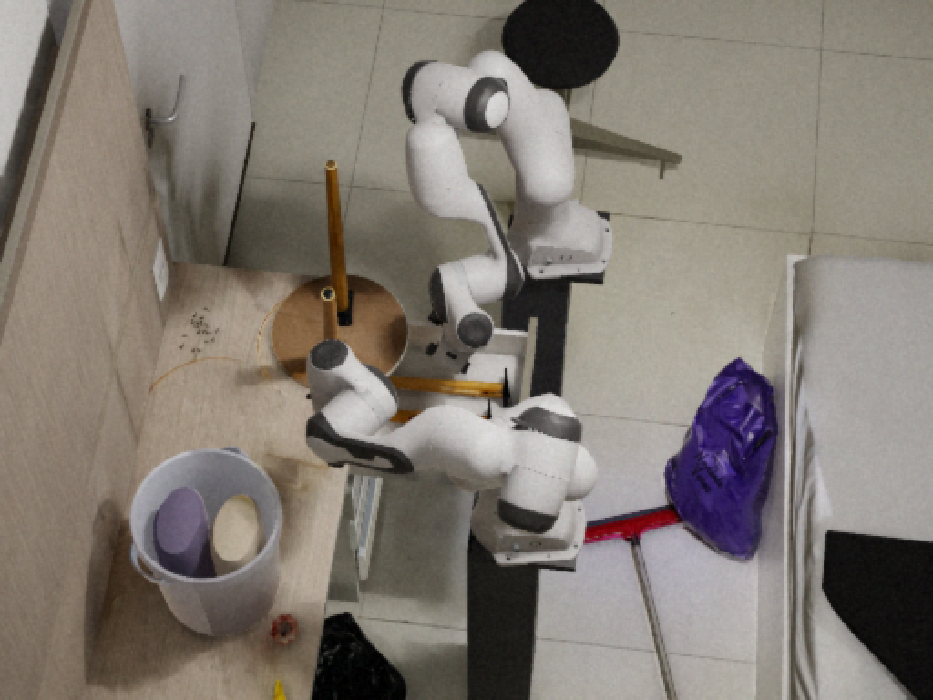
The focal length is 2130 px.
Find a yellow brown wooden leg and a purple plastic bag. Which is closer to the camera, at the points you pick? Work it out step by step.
Yellow brown wooden leg: at (339, 276), depth ≈ 430.1 cm
Purple plastic bag: at (731, 469), depth ≈ 486.7 cm
Compare the depths: 430.1 < 486.7
Closer: yellow brown wooden leg
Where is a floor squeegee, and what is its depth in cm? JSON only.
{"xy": [629, 522], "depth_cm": 499.1}
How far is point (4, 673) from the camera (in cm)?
341.1
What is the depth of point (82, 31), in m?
3.511
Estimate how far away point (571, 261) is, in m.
4.428
